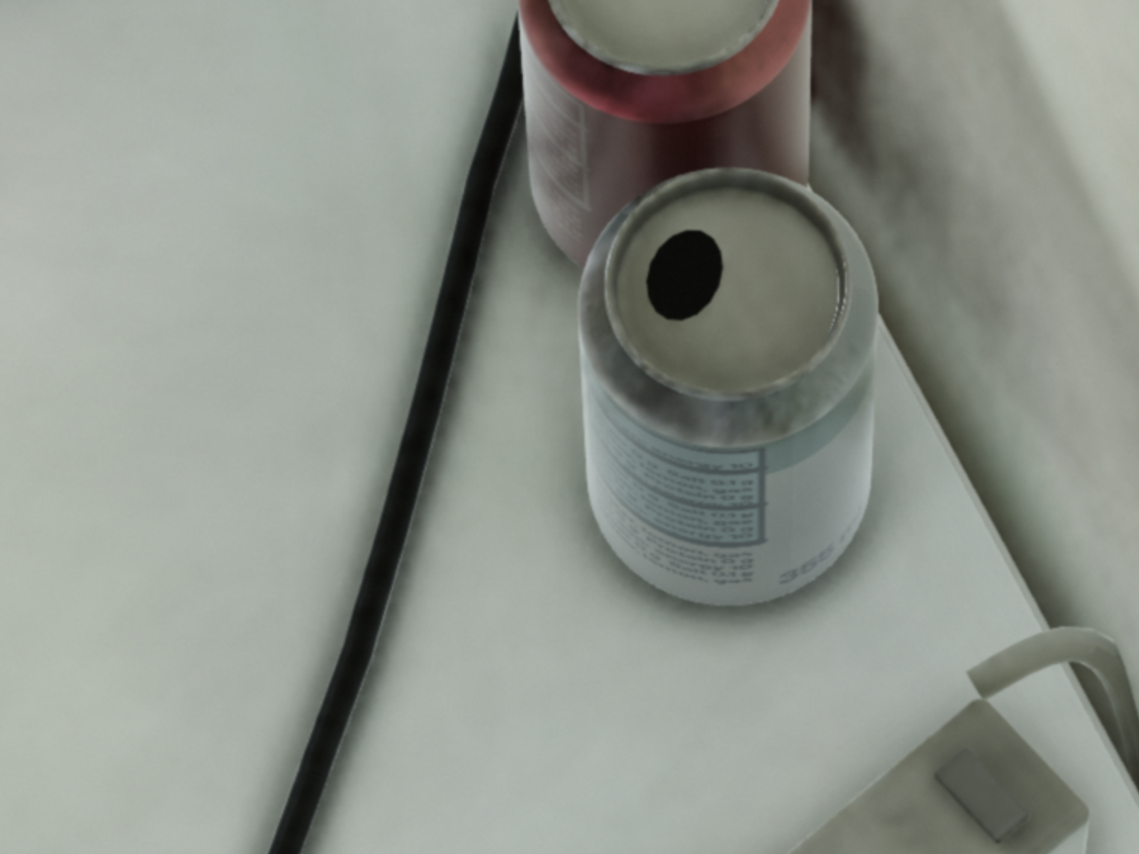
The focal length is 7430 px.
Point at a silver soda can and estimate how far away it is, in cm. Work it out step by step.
Position in the image: (702, 411)
Endpoints: (581, 386), (874, 386)
Size in pixels = 874 - 581 = 293 px
Real size: about 6.5 cm
Distance = focal length * real size / size in pixels = 7430 * 6.5 / 293 = 164.8 cm
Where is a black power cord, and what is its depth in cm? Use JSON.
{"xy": [419, 420], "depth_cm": 173.8}
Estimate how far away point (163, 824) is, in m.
1.714
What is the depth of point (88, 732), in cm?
172.4
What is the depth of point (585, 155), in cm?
168.4
